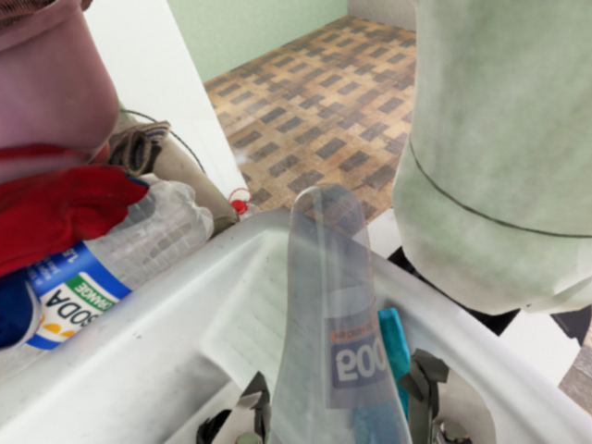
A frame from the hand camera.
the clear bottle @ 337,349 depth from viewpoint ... 121 mm.
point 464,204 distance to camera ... 209 mm.
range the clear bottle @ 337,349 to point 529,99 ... 155 mm.
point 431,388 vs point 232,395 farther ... Point 232,395.
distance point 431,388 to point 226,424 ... 79 mm.
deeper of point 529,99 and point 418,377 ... Point 529,99.
